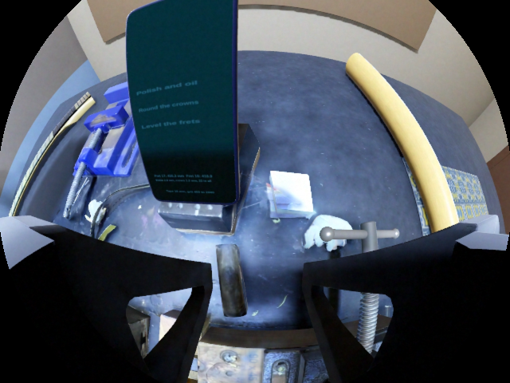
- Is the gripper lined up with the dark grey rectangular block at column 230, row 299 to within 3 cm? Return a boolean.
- False
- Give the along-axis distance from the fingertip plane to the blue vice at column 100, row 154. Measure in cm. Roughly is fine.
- 11 cm in the pointing direction.
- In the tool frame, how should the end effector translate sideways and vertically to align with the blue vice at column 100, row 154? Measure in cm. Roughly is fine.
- In the gripper frame, pointing the fingers straight at the blue vice at column 100, row 154 calls for a shift of 24 cm to the left and 10 cm up.
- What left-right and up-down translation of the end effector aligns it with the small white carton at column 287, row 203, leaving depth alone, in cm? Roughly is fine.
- 3 cm to the right and 4 cm up to line up with the small white carton at column 287, row 203.
